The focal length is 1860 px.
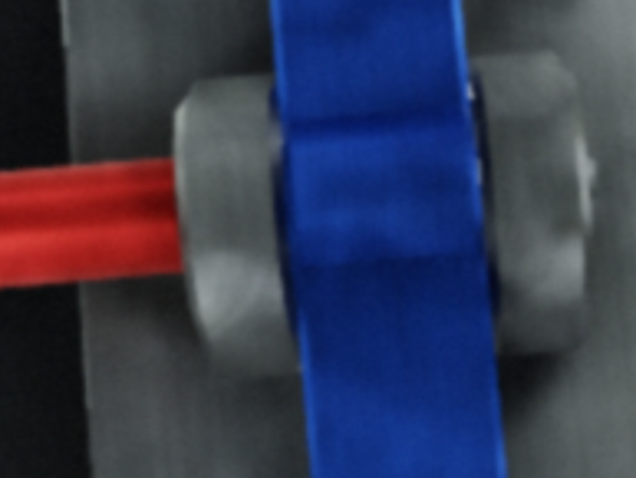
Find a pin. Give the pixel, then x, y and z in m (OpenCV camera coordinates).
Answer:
(34, 222), at (-0.027, -0.002, 0.178)

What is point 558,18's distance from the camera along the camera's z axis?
193 millimetres

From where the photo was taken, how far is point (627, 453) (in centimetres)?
18.7

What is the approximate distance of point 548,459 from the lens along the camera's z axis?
0.187m

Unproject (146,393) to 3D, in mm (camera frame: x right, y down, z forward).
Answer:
(-17, 16, 191)

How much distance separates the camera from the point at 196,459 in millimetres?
189

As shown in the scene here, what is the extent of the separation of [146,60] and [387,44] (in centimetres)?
3.1

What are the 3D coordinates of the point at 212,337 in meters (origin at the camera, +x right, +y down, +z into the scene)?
(-0.010, 0.010, 0.182)

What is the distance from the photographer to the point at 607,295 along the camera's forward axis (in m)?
0.189

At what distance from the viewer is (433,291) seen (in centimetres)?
17.3

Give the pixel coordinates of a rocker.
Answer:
[400, 318]

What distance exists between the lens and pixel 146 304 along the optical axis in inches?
7.55

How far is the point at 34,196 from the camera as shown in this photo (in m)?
0.178
